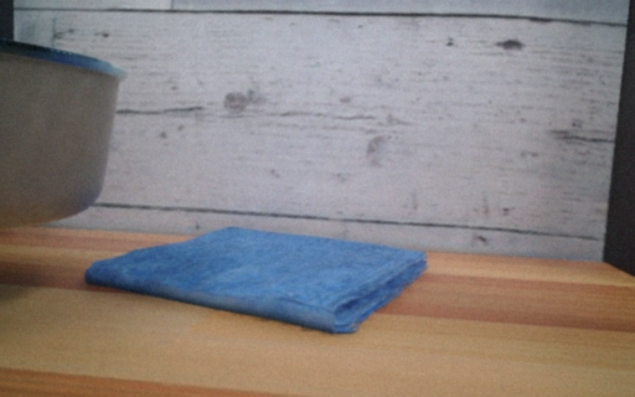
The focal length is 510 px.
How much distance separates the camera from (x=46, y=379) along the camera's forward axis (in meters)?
0.110

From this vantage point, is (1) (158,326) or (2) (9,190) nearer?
(2) (9,190)

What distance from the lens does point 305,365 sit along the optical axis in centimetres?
12.3

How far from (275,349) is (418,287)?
83 millimetres

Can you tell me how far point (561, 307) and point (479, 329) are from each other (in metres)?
0.046

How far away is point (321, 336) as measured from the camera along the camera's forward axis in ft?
0.464

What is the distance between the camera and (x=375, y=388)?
112 mm

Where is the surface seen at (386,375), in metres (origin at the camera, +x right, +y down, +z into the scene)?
(0.016, 0.041, 0.119)

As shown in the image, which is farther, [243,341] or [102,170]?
[102,170]

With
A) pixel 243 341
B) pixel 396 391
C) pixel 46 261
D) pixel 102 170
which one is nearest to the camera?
pixel 396 391

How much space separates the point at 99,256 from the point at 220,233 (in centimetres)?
5.7

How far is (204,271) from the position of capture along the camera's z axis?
185 millimetres

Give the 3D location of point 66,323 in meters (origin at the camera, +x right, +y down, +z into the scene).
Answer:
(-0.071, 0.035, 0.143)

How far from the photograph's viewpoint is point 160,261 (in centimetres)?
19.6

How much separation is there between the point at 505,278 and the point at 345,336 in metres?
0.104

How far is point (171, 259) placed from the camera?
0.652 feet

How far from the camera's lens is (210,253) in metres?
0.212
